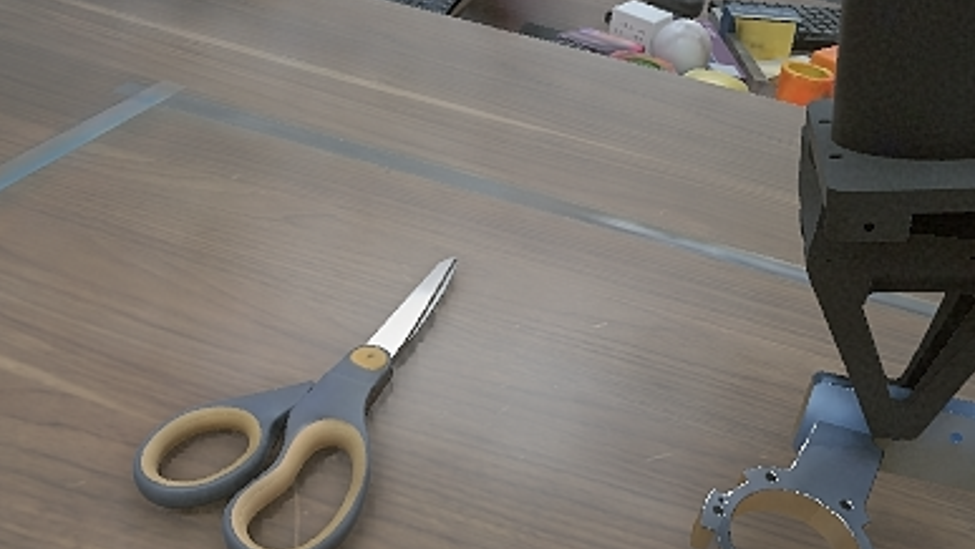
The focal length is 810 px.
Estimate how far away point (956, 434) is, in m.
0.28
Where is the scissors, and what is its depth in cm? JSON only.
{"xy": [308, 429], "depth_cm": 30.9}
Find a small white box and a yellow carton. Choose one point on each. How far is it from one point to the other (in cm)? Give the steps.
Small white box: pixel (638, 18), depth ≈ 90.3 cm
Yellow carton: pixel (774, 31), depth ≈ 98.6 cm
Gap across the image ≈ 18.2 cm
Depth gap = 98.6 - 90.3 = 8.3 cm
Distance = √(gap across the image² + depth gap²) = √(18.2² + 8.3²) = 20.0 cm
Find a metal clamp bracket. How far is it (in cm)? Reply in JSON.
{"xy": [847, 479], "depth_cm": 26.6}
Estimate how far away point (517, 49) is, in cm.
67.0
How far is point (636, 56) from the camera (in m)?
0.87
